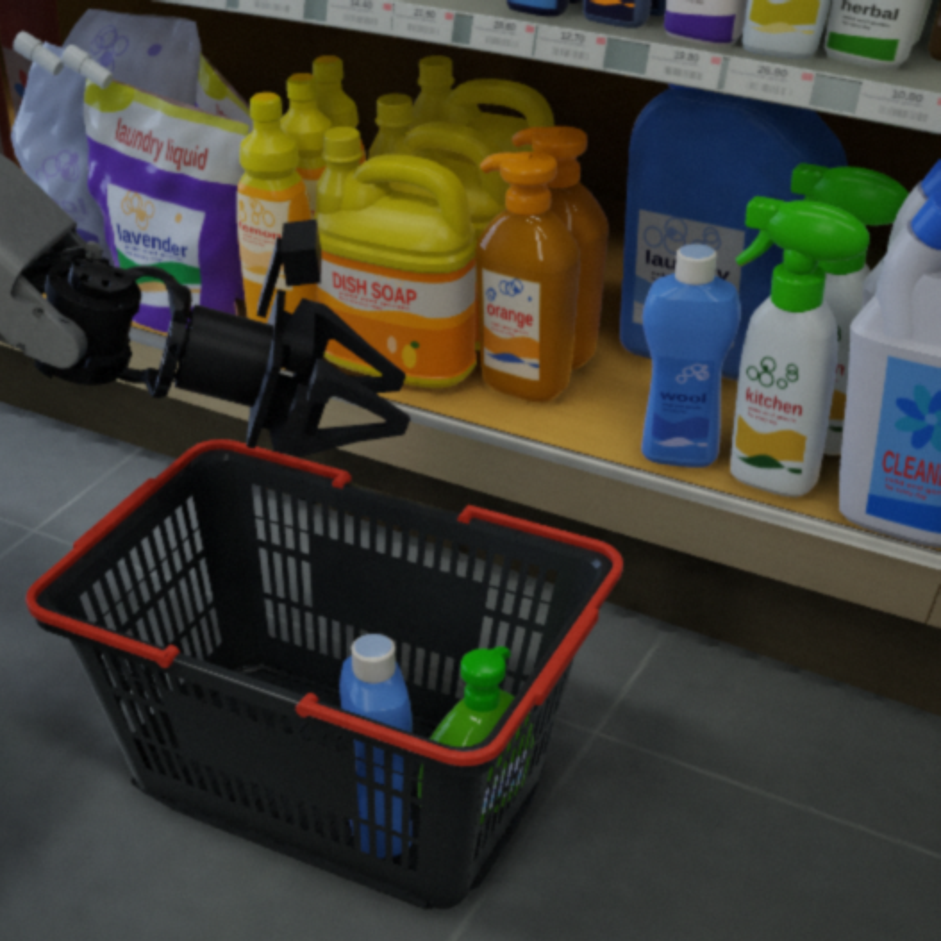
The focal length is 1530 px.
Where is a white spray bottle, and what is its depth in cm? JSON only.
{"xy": [770, 449], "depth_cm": 118.5}
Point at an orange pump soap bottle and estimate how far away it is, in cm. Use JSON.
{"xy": [507, 286], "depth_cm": 128.3}
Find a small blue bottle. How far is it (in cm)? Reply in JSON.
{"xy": [682, 343], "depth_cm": 117.8}
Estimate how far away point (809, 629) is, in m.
1.263
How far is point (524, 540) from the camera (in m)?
1.120
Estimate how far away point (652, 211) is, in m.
1.303
